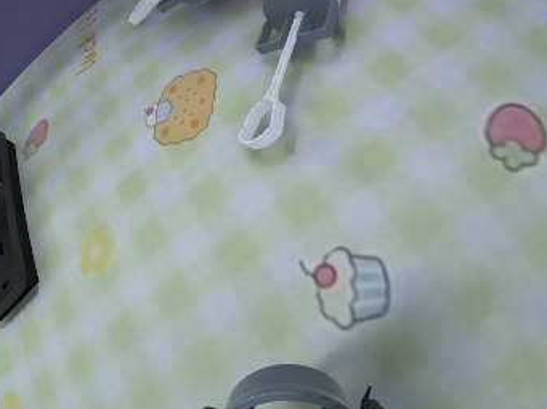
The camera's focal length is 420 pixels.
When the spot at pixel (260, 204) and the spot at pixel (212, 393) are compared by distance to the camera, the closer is the spot at pixel (212, 393).
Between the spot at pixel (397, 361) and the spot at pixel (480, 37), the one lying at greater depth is the spot at pixel (480, 37).
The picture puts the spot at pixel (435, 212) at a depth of 20.4 centimetres.
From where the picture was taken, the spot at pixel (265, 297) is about 22.1 centimetres away.
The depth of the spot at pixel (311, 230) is 22.6 centimetres.
